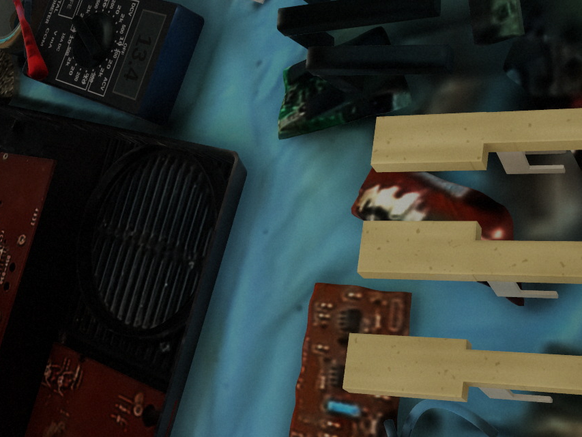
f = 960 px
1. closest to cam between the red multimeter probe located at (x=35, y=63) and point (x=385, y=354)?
For the red multimeter probe located at (x=35, y=63) versus point (x=385, y=354), closer to the camera is point (x=385, y=354).
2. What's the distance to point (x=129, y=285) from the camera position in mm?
The picture puts point (x=129, y=285) at a depth of 508 mm.
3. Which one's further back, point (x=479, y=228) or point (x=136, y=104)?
Of point (x=479, y=228) and point (x=136, y=104), the one farther from the camera is point (x=136, y=104).
